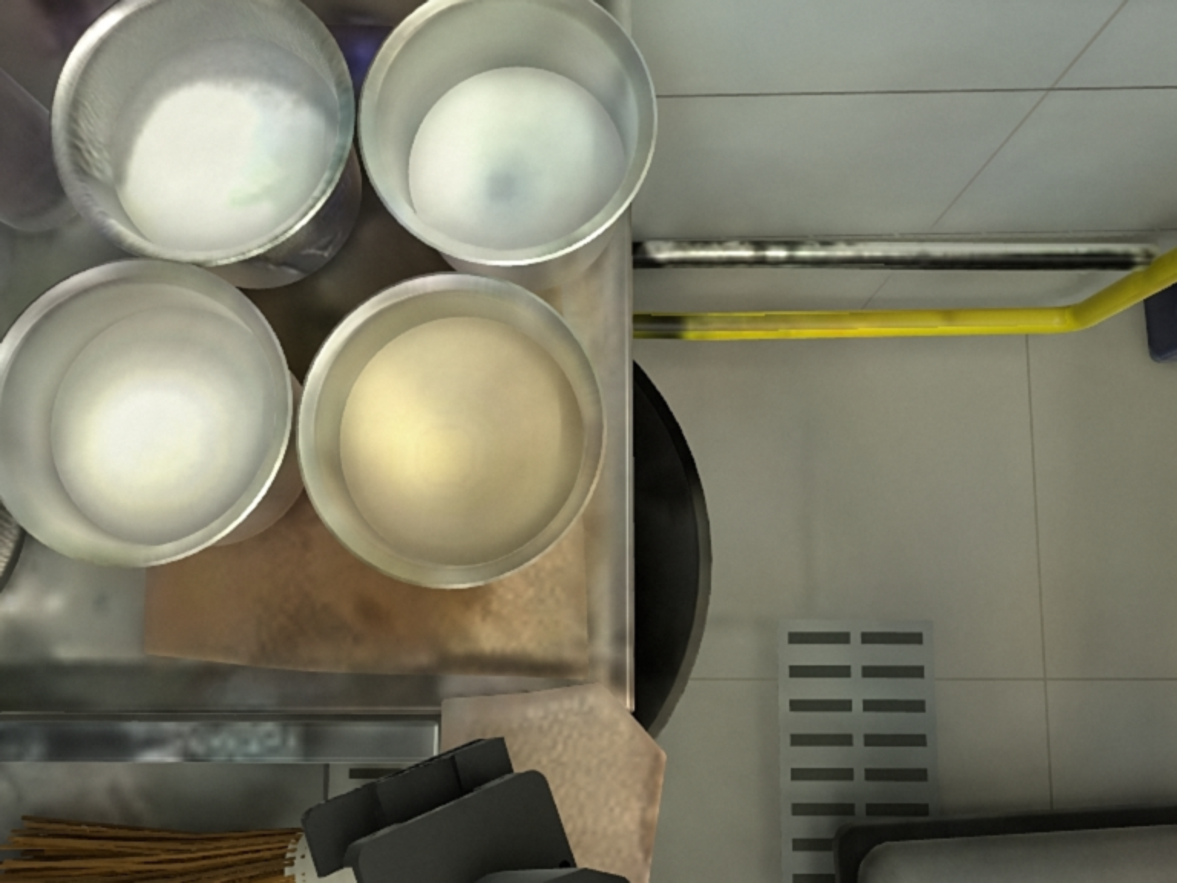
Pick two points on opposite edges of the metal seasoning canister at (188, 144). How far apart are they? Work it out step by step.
Physical size ≈ 12.7 cm
Opposite edges: (50, 144), (354, 144)
Size in the image = 354 - 50 = 304 px
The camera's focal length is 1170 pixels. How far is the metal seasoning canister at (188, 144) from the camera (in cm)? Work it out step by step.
Depth = focal length · physical size / size in the image = 1170 · 12.7 / 304 = 48.9 cm
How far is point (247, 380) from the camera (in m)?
0.51
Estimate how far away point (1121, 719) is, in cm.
131.7
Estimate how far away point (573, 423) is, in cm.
50.2
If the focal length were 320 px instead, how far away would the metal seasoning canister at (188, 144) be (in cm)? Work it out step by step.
Depth = focal length · physical size / size in the image = 320 · 12.7 / 304 = 13.4 cm
